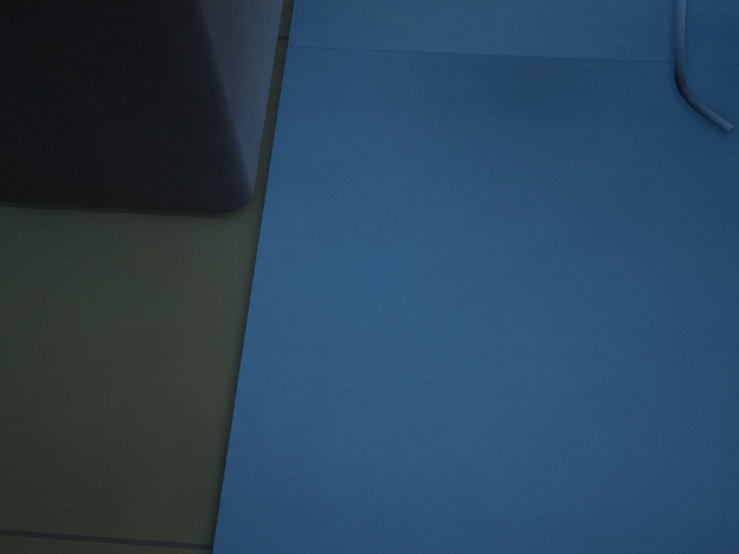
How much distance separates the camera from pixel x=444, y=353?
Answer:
82.6 centimeters
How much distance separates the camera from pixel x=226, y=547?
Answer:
75.1 centimeters
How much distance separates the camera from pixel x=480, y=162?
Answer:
92.1 centimeters
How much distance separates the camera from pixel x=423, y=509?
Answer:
76.1 centimeters
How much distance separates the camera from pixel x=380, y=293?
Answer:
85.6 centimeters
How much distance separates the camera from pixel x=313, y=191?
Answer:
91.0 centimeters
